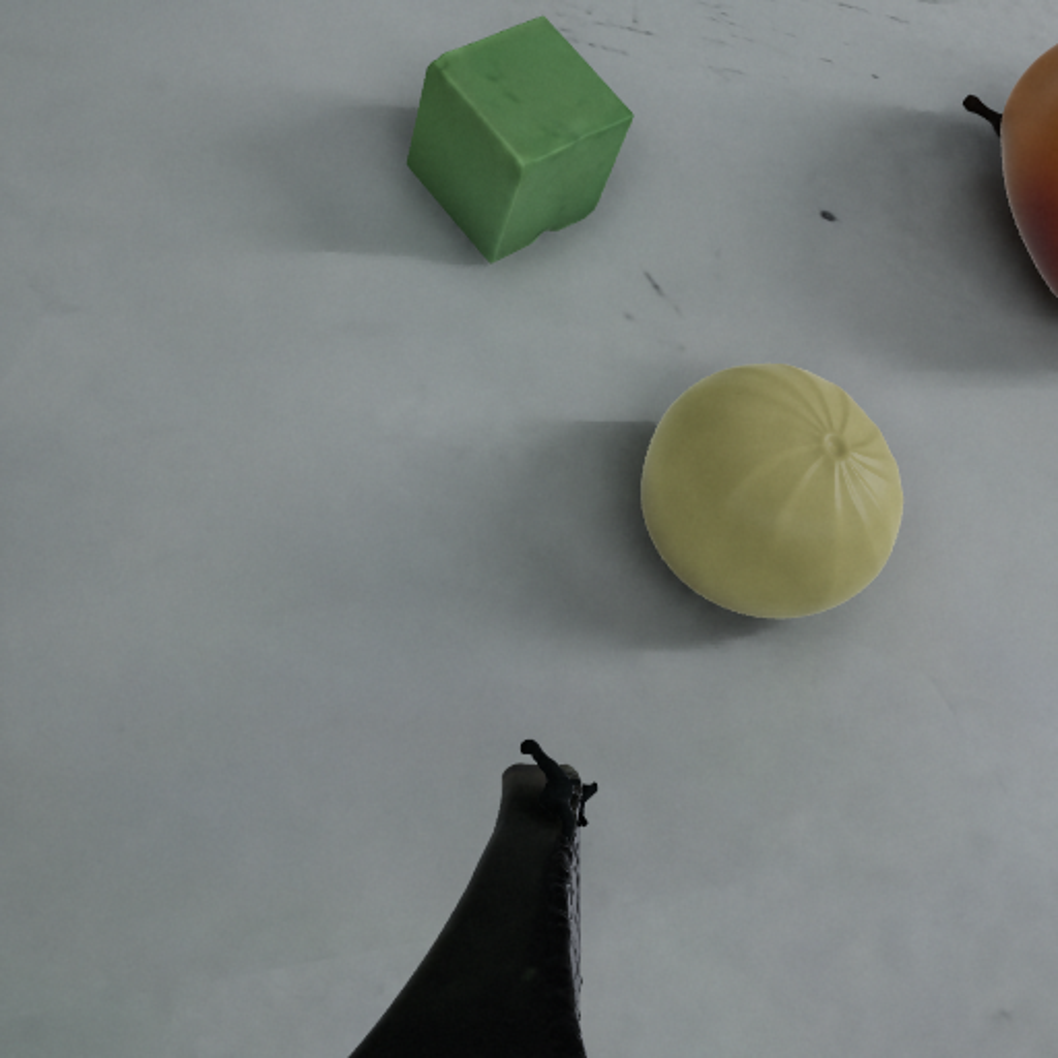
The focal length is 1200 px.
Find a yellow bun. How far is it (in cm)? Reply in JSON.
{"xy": [771, 534], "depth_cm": 23.5}
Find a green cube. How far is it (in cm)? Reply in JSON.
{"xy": [548, 168], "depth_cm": 26.5}
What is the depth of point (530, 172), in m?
0.261
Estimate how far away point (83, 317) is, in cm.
25.2
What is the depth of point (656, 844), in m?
0.234
